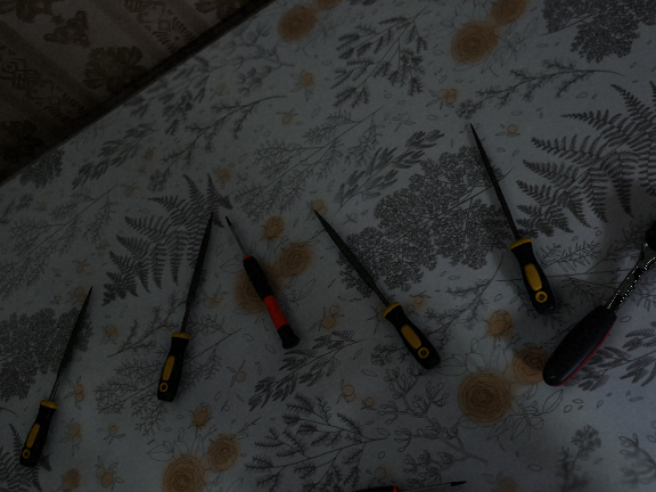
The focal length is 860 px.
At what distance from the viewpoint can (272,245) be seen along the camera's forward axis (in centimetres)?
75.7

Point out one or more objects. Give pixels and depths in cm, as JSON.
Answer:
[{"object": "orange black screwdriver", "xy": [265, 293], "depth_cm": 72.9}, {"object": "long yellow black file", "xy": [163, 391], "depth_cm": 73.3}]

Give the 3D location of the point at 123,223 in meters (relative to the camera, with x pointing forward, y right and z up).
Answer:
(0.832, -0.199, 0.022)

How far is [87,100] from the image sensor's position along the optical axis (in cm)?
89.9

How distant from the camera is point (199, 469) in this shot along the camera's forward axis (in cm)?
71.1

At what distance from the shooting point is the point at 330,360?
69.8cm

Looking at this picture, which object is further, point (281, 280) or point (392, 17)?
point (392, 17)

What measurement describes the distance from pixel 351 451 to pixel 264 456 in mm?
74

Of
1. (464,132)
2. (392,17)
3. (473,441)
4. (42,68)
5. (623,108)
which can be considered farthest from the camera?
(42,68)

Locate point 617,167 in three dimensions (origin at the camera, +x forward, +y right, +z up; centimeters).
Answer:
(66.0, 21.8, 5.9)

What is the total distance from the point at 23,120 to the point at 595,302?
0.596m

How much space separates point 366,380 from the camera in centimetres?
68.0

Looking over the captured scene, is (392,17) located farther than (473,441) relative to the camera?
Yes

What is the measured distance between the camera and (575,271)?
646 mm

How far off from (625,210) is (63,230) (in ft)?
1.741

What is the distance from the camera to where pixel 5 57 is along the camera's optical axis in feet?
2.673

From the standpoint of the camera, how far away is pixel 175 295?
779 millimetres

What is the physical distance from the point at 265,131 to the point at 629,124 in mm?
317
